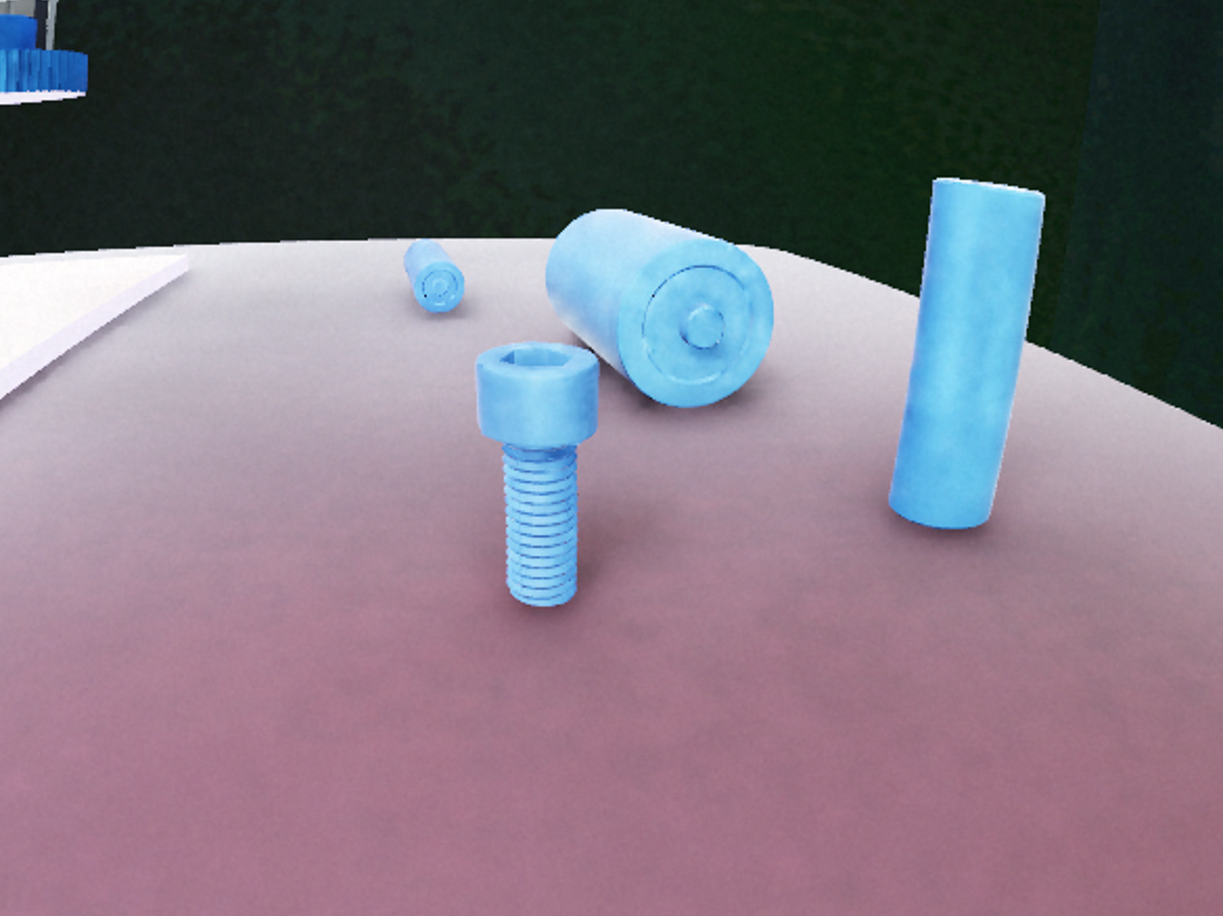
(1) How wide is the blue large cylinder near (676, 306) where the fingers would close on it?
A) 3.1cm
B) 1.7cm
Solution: A) 3.1cm
